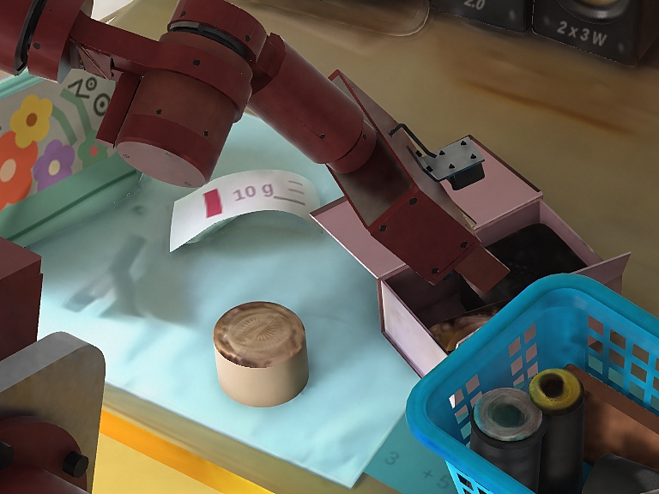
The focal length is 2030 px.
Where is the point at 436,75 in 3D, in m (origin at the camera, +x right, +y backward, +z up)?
(0.089, -1.698, 0.143)

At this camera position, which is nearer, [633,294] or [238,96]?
[238,96]

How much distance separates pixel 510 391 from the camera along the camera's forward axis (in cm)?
131.7

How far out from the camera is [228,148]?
65.20 inches

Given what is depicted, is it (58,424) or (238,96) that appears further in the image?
(238,96)

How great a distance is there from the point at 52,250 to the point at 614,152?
0.452 m

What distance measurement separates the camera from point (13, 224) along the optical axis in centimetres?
156.8

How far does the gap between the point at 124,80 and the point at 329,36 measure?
562mm

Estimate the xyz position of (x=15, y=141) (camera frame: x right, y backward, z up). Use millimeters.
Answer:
(-238, -1537, 79)

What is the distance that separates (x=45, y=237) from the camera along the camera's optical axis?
1602 mm

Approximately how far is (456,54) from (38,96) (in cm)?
37.5

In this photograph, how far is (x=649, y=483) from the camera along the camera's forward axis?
1.323 metres

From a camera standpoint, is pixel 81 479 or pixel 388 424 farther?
pixel 388 424

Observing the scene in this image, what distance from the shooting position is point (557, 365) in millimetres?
1396

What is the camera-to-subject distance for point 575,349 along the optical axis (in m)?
1.387

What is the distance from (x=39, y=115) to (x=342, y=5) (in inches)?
12.78

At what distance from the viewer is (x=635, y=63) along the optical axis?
1683mm
